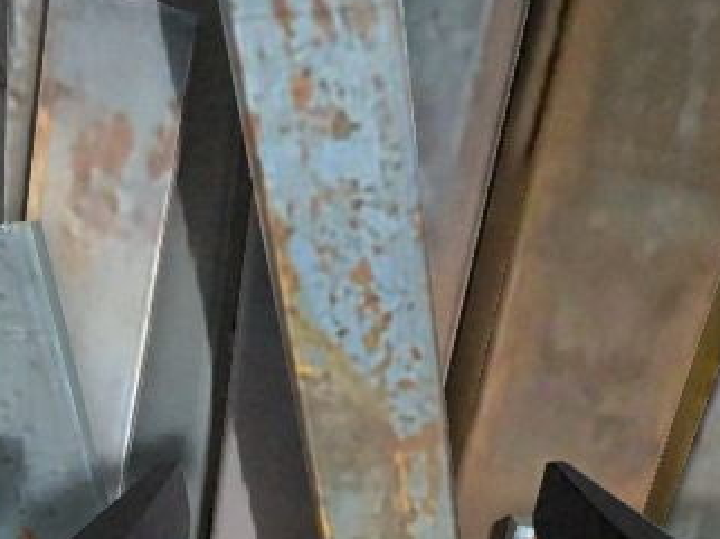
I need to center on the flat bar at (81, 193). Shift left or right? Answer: left
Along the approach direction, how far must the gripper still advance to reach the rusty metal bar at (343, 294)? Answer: 7.0 centimeters
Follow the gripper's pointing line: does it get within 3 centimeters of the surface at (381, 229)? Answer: yes
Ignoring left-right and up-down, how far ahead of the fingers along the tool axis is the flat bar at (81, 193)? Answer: 9.8 centimeters
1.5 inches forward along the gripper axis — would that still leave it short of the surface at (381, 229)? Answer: yes
